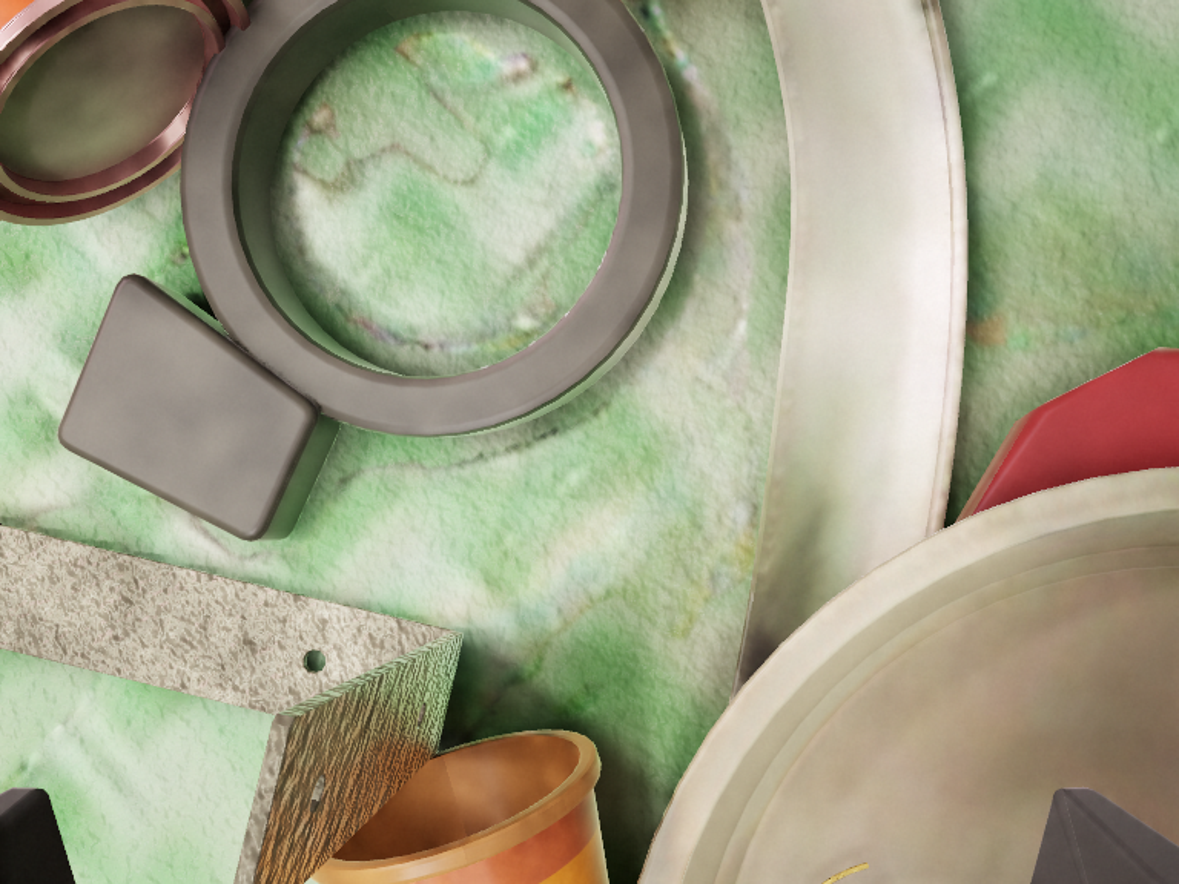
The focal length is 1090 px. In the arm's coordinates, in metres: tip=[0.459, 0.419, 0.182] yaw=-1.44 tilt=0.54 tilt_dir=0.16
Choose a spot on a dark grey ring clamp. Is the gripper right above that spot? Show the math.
Dark grey ring clamp: pixel (212, 442)
Spot straight below the gripper: (586, 644)
Offset right in the image ~ -0.079 m
Offset up in the image ~ 0.044 m
Image right, in the arm's axes = (cos(yaw), sin(yaw)) = (cos(-1.44), sin(-1.44)) = (0.130, -0.991)
Image up, in the arm's axes = (-sin(yaw), cos(yaw)) = (0.991, 0.130)
Move = offset right * image right + offset up * image up = -0.079 * (0.130, -0.991) + 0.044 * (0.991, 0.130) = (0.033, 0.084) m
Target = tip + move = (0.459, 0.419) + (0.033, 0.084) = (0.492, 0.503) m
Length of the move = sqrt(0.033**2 + 0.084**2) = 0.090 m
Lined up (within 0.02 m)? 0.090 >= 0.02, so no
